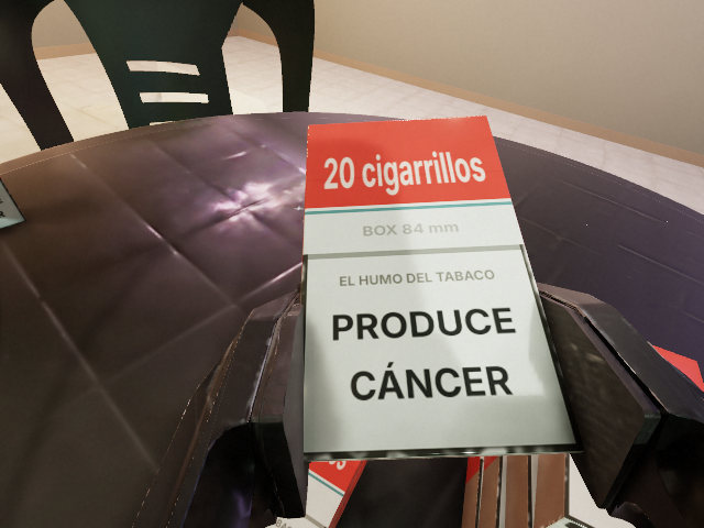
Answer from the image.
* **excess range of the point at (232, 194) relative to the point at (124, 483):** 0.20 m
* **the cigarette pack at pixel (406, 308)/the point at (45, 185) closer to camera:** the cigarette pack at pixel (406, 308)
* **depth at the point at (102, 325):** 0.25 m
* **measured depth of the point at (558, 421):** 0.07 m
